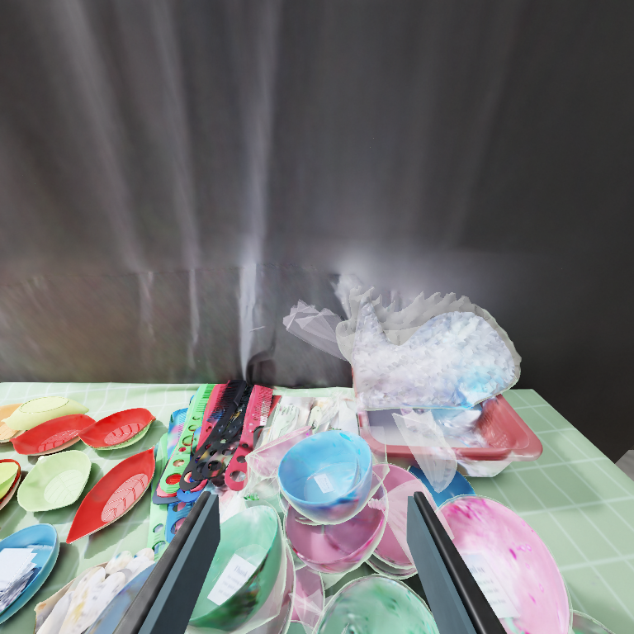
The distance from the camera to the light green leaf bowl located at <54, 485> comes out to 0.346 metres.
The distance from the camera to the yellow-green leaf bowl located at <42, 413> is 0.419 metres.
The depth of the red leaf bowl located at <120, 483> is 0.345 metres.
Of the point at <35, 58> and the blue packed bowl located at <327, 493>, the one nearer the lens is the blue packed bowl located at <327, 493>.
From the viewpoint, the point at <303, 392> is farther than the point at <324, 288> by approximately 0.087 metres.
